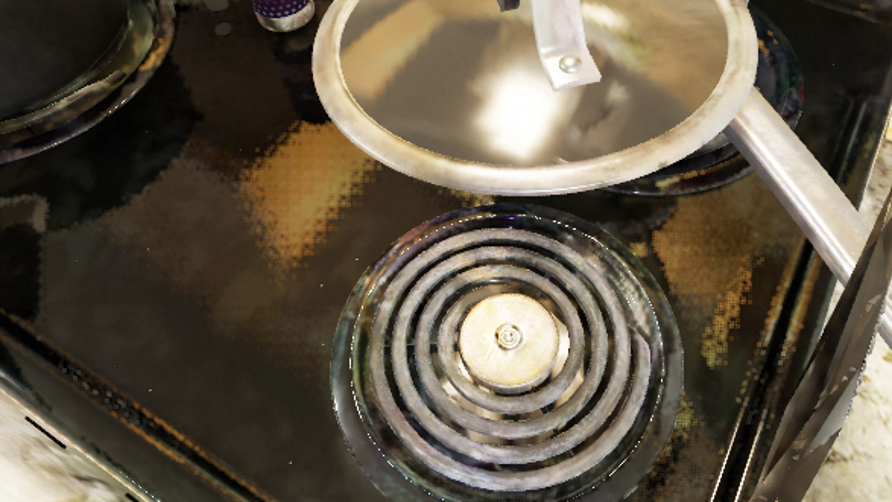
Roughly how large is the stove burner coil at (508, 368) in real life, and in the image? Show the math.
Physical size ≈ 14.3 cm
Edge pixels: (431, 247), (576, 476)
Size in the image = √((576 − 431)² + (476 − 247)²) = 271 px
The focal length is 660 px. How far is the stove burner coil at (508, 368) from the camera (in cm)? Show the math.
Depth = focal length × physical size / size in the image = 660 × 14.3 / 271 = 34.8 cm
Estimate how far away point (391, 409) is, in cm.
32.7
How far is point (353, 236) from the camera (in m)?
0.404
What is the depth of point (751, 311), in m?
0.369
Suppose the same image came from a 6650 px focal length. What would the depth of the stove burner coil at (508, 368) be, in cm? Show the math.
Depth = focal length × physical size / size in the image = 6650 × 14.3 / 271 = 350.9 cm
